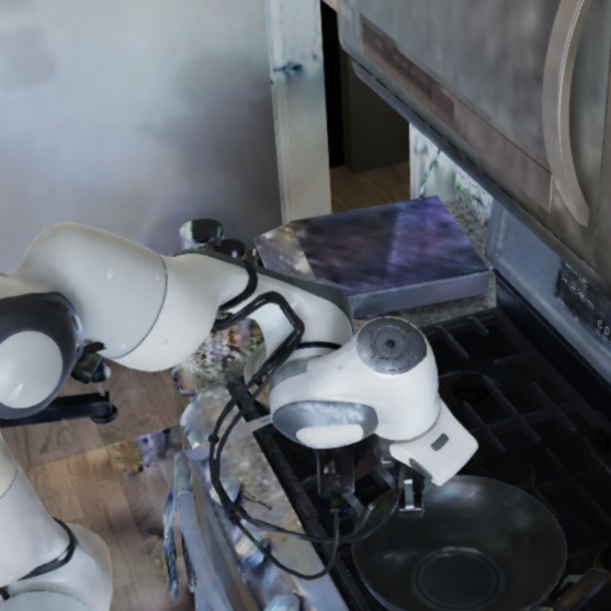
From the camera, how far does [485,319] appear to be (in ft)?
7.20

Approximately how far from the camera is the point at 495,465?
189.5cm

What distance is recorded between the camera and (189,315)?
120.0cm

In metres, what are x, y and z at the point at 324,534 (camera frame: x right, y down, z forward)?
(0.025, 0.315, 1.763)

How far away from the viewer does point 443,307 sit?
2.27 m

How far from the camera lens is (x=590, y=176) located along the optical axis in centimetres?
129.8

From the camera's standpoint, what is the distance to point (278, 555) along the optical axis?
68.75 inches

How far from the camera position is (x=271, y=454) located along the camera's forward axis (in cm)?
194.2

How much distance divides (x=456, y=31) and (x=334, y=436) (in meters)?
0.48

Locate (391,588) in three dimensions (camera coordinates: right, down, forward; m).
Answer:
(0.109, 0.363, 1.645)

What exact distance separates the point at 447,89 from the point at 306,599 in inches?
26.30

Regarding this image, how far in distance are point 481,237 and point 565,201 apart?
1.13m

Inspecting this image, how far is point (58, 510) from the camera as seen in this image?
326.7 centimetres
